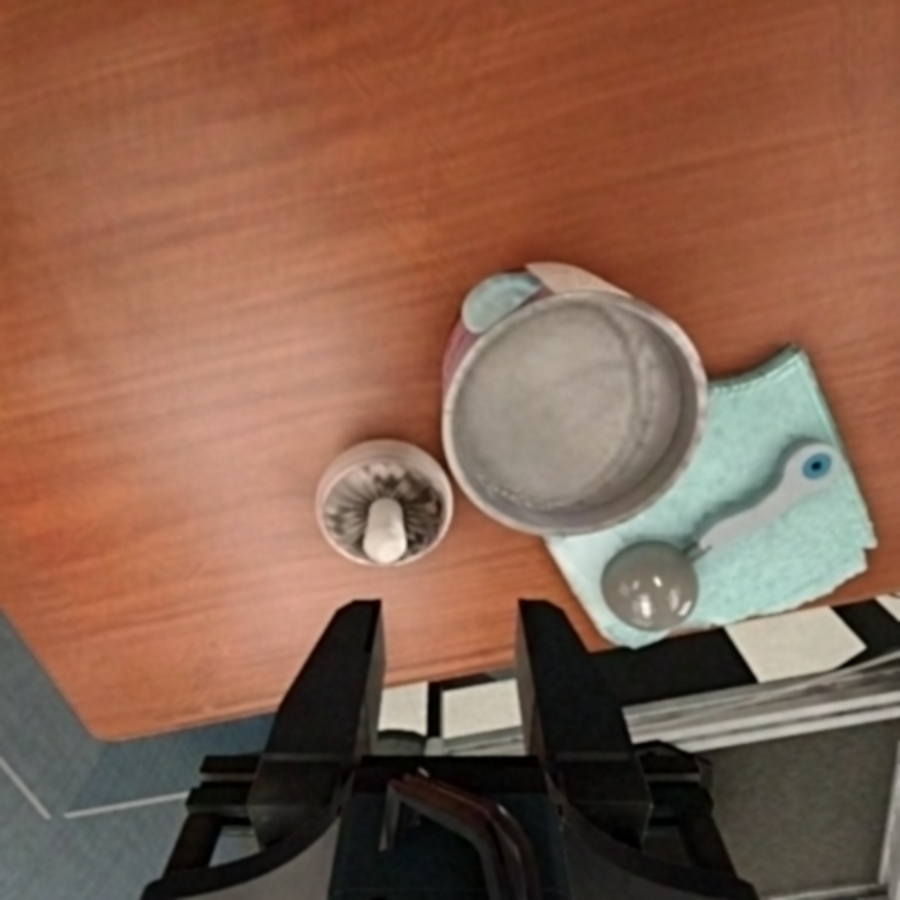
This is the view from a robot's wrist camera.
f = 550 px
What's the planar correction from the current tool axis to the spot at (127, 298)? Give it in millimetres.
Move the gripper 103 mm left and 75 mm up.
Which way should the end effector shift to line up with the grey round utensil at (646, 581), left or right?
The grey round utensil at (646, 581)? right.
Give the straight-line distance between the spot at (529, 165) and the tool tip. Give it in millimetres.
134 mm.
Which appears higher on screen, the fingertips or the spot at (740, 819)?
The fingertips are higher in the image.
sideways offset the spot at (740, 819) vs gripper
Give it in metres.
Just about 0.189 m right.
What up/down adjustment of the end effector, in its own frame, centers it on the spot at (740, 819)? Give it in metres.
The up/down offset of the spot at (740, 819) from the tool axis, in the end effector's frame, is 0.265 m down.
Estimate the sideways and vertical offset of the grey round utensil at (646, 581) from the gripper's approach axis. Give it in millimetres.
Go 69 mm right and 18 mm down.
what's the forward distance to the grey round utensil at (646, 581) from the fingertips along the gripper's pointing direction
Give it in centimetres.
Still 4.0 cm.
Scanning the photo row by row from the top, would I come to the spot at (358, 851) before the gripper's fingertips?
No.
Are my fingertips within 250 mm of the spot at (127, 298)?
yes
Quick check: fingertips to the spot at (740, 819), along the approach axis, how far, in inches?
Close to 4.1 in.
